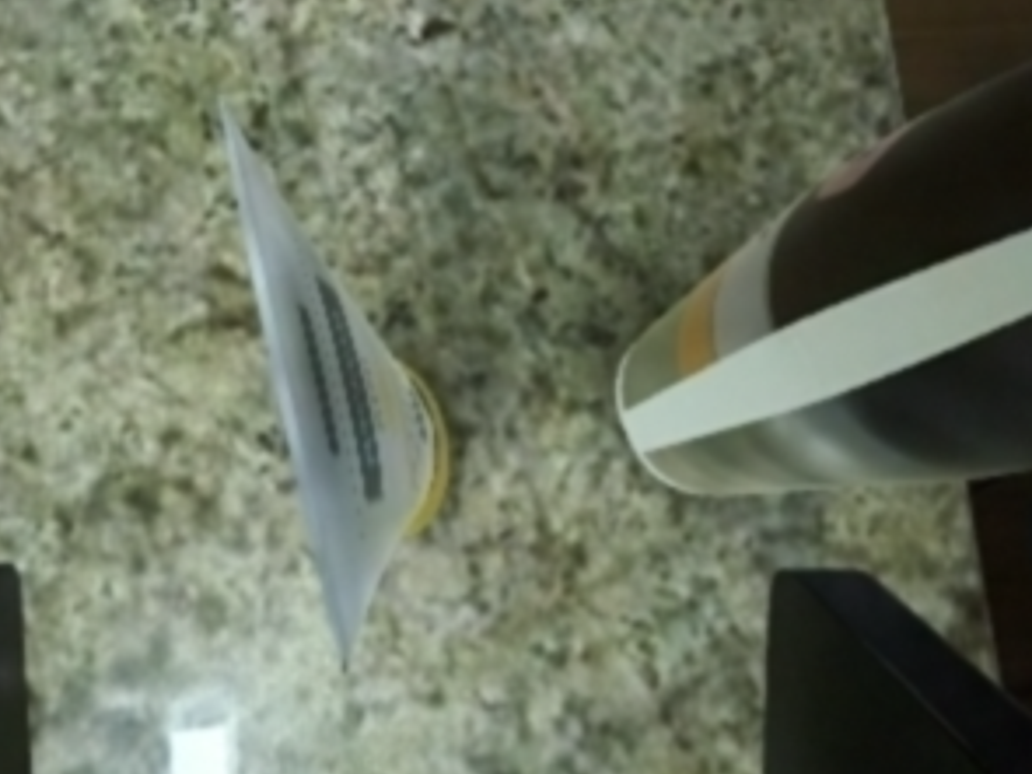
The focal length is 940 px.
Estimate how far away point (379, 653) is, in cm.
24.4
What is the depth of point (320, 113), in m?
0.270
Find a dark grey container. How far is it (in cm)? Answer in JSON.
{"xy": [897, 267], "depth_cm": 10.7}
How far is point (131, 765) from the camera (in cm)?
24.0
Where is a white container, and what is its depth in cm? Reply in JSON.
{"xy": [334, 362], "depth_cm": 11.9}
